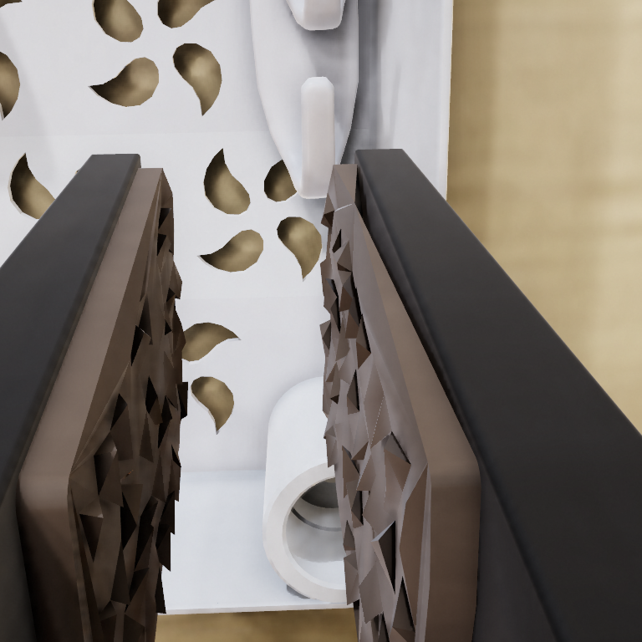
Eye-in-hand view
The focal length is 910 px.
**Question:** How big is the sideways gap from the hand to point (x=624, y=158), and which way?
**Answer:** Right: 5.9 centimeters

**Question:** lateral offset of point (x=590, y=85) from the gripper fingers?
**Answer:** Right: 5.2 centimeters

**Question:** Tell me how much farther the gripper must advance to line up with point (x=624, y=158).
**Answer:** 6.4 centimeters

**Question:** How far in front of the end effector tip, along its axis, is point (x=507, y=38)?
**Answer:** 6.7 centimeters

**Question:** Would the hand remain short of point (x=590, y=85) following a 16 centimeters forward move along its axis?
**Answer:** No

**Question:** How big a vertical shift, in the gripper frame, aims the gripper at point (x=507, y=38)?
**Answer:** Up: 1.2 centimeters

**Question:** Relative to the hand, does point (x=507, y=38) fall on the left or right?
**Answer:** Right

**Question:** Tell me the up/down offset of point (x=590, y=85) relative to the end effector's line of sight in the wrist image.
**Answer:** Up: 0.5 centimeters

